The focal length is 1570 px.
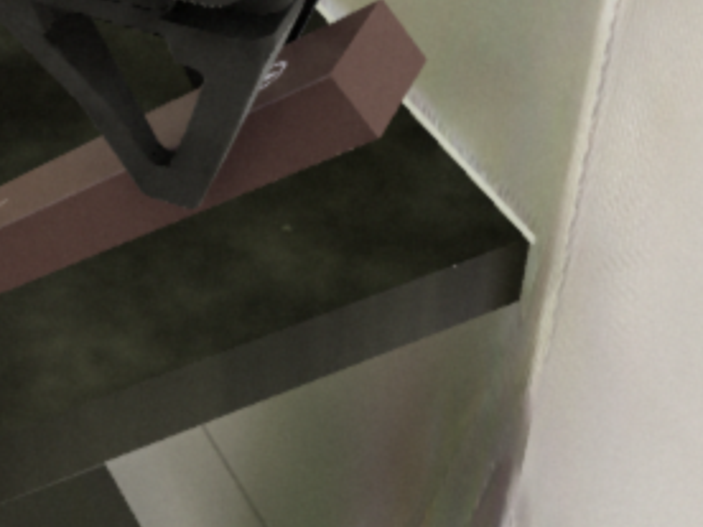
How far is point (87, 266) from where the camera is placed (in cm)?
56.1

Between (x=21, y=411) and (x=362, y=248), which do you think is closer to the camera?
(x=21, y=411)

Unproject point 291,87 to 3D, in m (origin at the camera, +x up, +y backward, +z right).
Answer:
(0.038, -0.338, -0.013)

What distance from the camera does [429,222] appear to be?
0.583 m

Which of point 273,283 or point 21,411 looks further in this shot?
point 273,283

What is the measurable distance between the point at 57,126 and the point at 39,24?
30.0 centimetres

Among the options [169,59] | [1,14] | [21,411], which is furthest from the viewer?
[169,59]

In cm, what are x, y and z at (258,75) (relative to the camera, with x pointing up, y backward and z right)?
(3.7, -30.6, -1.8)

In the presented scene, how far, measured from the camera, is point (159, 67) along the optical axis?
64.0cm

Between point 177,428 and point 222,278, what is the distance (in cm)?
5.6

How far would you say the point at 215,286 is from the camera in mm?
556

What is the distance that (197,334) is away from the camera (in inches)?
21.27

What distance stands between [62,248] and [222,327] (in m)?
0.147

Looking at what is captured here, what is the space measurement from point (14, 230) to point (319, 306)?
0.550 feet

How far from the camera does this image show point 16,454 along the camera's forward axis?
20.35 inches

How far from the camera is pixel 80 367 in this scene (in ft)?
1.731

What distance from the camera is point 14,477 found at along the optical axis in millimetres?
524
